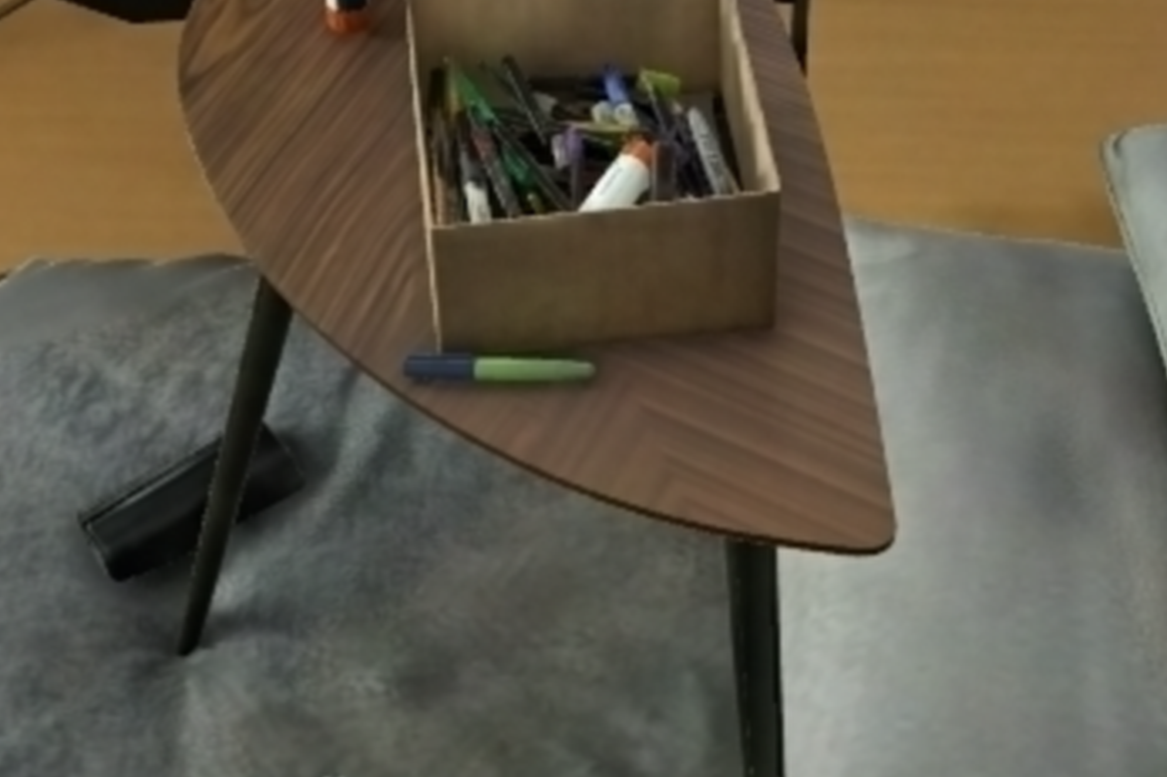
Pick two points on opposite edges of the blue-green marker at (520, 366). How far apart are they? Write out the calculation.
True size ~ 10.8 cm
Edge pixels: (404, 366), (591, 366)
Size in pixels = 591 - 404 = 187 px
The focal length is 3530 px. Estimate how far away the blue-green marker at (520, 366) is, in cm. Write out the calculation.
Depth = focal length * true size / size in pixels = 3530 * 10.8 / 187 = 203.9 cm
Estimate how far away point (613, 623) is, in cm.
254.5
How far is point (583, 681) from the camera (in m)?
2.502
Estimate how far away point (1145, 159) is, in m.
2.556
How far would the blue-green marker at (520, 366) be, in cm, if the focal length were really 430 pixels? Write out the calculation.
Depth = focal length * true size / size in pixels = 430 * 10.8 / 187 = 24.8 cm
